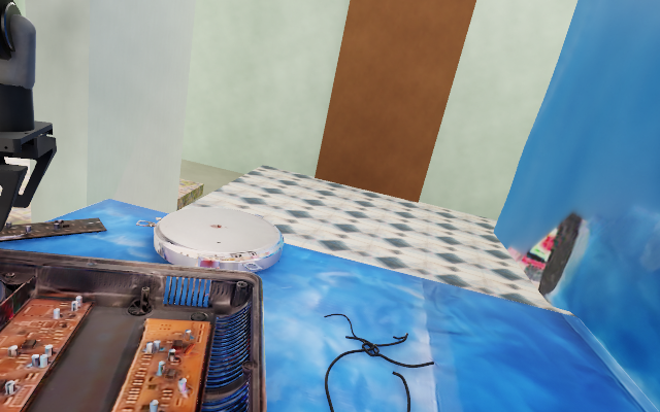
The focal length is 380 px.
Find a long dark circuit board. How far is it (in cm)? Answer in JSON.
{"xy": [34, 228], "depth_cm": 53.2}
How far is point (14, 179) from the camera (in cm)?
36.6
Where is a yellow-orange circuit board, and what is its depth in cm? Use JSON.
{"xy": [159, 372], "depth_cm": 32.9}
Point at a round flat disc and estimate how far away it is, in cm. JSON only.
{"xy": [180, 234], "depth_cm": 54.7}
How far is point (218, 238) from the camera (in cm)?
55.9
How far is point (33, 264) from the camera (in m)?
0.393
